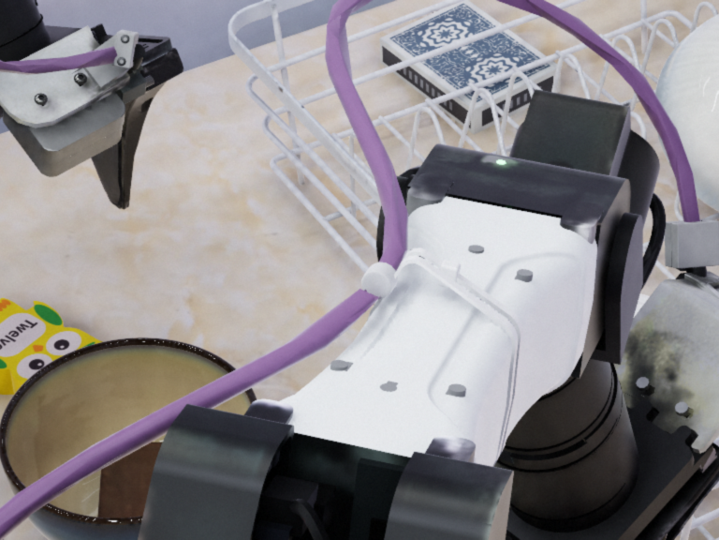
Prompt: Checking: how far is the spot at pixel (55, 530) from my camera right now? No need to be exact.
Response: about 1.2 meters

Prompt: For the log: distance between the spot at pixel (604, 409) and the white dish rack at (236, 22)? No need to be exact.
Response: about 0.5 meters

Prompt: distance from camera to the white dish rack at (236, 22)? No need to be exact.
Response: about 1.4 meters

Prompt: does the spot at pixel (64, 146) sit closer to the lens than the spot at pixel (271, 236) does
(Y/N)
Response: Y

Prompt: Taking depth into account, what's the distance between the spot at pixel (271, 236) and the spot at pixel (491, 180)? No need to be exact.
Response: about 0.6 meters

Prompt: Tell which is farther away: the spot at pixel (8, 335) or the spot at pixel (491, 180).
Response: the spot at pixel (8, 335)

